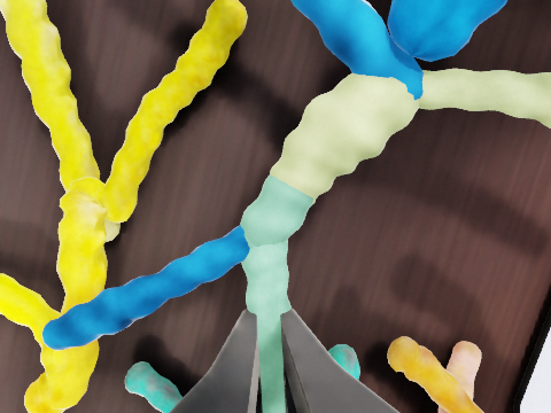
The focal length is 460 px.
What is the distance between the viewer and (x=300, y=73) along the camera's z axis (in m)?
0.140

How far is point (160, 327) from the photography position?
148 mm

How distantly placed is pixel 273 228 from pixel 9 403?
117 mm

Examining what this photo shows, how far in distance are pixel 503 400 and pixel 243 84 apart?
134 millimetres

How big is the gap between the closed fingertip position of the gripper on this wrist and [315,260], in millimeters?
38

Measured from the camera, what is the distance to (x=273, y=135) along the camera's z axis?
0.466 ft

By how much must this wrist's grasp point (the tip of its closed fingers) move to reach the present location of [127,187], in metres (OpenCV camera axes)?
(-0.039, -0.035, 0.009)

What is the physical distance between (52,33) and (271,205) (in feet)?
0.254

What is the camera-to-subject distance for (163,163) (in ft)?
0.462

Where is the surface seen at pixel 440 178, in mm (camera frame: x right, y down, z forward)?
(51, -9, 148)

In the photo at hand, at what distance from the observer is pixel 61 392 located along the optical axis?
12.6cm

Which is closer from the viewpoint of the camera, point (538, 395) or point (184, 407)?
point (184, 407)

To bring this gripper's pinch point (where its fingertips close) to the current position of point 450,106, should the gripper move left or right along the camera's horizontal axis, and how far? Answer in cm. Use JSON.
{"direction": "right", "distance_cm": 3.9}

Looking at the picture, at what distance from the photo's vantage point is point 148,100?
0.121m

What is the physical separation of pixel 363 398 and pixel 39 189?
0.116 meters

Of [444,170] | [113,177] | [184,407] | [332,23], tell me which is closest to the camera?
[184,407]

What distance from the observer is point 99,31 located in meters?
0.134

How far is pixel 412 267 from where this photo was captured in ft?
0.497

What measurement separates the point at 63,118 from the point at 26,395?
7.9 centimetres

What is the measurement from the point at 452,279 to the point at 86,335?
0.366 ft

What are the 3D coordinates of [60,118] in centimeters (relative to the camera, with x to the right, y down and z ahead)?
(-5.9, -2.4, 12.4)

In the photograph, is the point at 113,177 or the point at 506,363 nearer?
the point at 113,177

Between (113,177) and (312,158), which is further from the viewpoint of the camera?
(113,177)

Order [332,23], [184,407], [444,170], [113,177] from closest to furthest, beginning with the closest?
1. [184,407]
2. [332,23]
3. [113,177]
4. [444,170]

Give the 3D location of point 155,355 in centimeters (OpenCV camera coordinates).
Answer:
(-3.9, 4.9, 14.9)

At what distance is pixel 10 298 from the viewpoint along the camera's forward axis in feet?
0.421

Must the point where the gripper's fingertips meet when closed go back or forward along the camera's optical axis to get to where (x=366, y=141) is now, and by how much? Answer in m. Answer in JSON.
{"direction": "back", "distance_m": 0.020}
